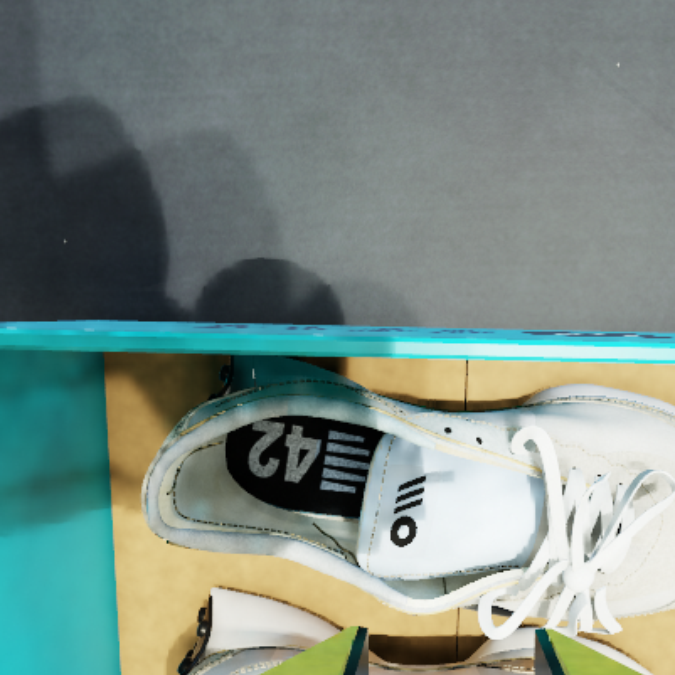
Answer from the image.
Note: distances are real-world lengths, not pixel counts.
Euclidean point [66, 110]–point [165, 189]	6.5 cm
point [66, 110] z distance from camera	36.6 cm
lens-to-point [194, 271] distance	36.0 cm
